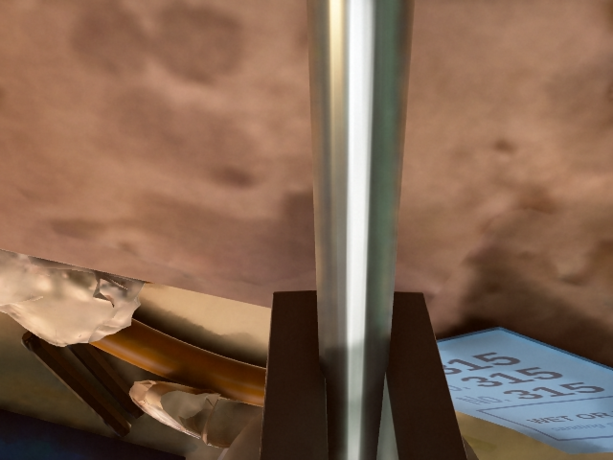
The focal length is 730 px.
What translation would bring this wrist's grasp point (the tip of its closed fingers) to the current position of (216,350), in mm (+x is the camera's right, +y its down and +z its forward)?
(-31, 17, 104)

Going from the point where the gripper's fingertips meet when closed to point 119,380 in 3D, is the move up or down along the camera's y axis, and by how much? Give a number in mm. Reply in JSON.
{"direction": "down", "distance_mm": 27}

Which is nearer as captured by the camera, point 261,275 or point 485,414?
point 261,275

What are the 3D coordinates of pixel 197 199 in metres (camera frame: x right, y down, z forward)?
(-0.020, -0.005, 0.133)

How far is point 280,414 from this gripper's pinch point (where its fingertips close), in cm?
2.7

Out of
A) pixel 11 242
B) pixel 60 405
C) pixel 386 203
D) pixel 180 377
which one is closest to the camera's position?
pixel 386 203

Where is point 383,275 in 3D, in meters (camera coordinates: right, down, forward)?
(0.007, 0.004, 0.070)

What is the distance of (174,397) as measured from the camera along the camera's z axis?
0.190m

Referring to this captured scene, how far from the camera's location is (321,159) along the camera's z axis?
2.39 inches

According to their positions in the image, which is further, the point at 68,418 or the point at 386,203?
the point at 68,418

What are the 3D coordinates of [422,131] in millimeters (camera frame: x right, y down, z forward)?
(19, -16, 122)

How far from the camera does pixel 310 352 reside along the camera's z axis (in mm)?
86

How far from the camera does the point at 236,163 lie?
0.127 meters

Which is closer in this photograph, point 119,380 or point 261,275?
point 261,275

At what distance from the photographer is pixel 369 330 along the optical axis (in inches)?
2.92

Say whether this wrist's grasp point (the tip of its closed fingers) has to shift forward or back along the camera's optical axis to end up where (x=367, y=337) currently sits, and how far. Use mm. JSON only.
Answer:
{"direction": "back", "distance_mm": 28}

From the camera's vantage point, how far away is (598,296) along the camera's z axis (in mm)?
150

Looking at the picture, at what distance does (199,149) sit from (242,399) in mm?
99

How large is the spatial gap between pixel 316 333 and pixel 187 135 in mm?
49

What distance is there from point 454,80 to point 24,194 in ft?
0.257

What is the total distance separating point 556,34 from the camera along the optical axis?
0.110 metres

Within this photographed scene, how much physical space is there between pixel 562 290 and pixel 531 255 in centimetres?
1.3

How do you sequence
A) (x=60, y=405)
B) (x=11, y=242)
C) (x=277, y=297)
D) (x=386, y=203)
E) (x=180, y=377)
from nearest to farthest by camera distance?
(x=386, y=203)
(x=277, y=297)
(x=11, y=242)
(x=180, y=377)
(x=60, y=405)

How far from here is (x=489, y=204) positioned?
0.437 feet

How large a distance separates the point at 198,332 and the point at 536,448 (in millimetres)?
122

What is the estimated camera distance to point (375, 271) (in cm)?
6.9

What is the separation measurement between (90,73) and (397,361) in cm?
6.7
